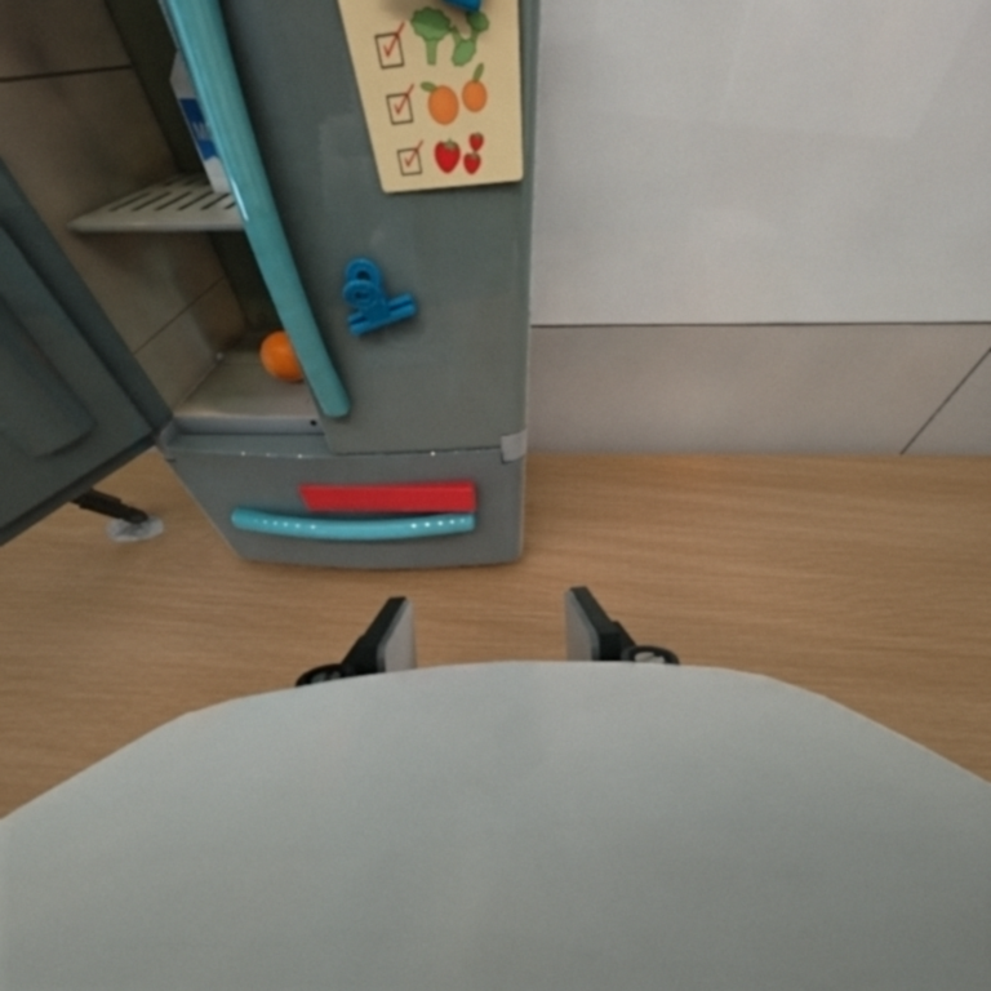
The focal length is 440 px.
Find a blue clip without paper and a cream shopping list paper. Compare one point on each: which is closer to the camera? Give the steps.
Blue clip without paper: at (377, 298), depth ~ 29.3 cm
Cream shopping list paper: at (460, 115), depth ~ 24.1 cm
Compare the depths: 24.1 < 29.3
Answer: cream shopping list paper
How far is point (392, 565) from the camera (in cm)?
54.8
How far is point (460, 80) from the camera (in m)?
0.23
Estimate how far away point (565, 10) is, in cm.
38.2
